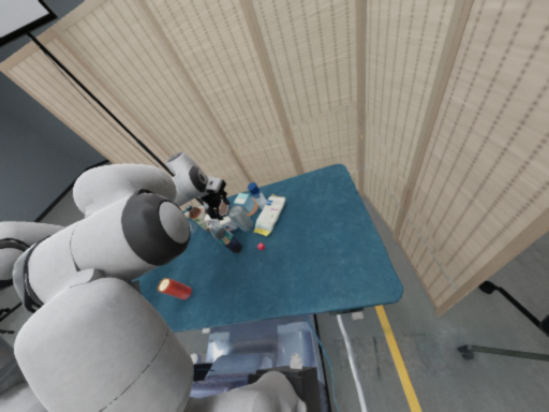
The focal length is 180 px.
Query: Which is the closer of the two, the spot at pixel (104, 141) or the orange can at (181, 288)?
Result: the orange can at (181, 288)
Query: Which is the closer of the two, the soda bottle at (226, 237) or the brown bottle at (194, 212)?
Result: the soda bottle
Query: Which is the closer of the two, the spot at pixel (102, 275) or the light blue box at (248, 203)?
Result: the spot at pixel (102, 275)
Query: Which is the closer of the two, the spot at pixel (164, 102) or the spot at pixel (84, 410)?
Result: the spot at pixel (84, 410)
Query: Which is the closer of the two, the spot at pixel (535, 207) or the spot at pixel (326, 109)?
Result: the spot at pixel (535, 207)
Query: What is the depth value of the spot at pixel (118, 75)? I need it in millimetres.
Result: 1071 mm
